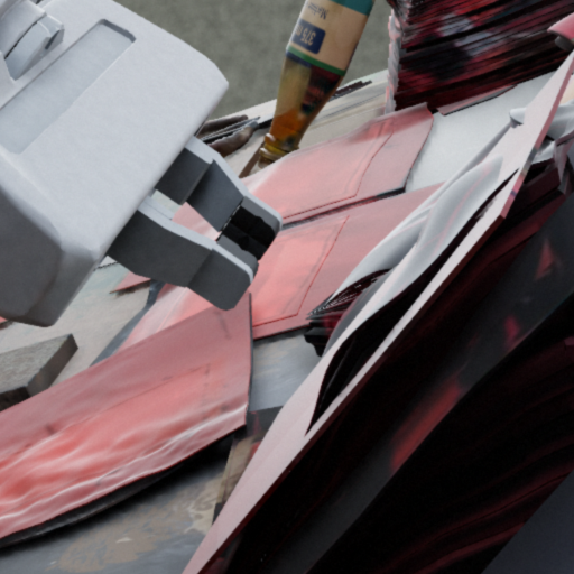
The distance of the surface at x=407, y=177 from the machine oil bottle at pixel x=309, y=58 is about 9.2 in.
Between the machine oil bottle at pixel x=309, y=58 and the surface at x=407, y=177, the nearer to the camera turns out to be the surface at x=407, y=177.
Of the surface at x=396, y=284 and the surface at x=38, y=170, the one in front from the camera's view is the surface at x=38, y=170.
The image puts the surface at x=522, y=232 at a depth of 24.4 in.
Between the surface at x=496, y=94 and the surface at x=441, y=260, the object deeper in the scene is the surface at x=496, y=94.
The surface at x=233, y=209 sits 25.3 in from the camera.
The surface at x=396, y=284 lies at a distance from the surface at x=38, y=170 of about 6.7 in.
The 3D distance between the surface at x=441, y=260 and the surface at x=233, y=209 comes to 3.1 in.
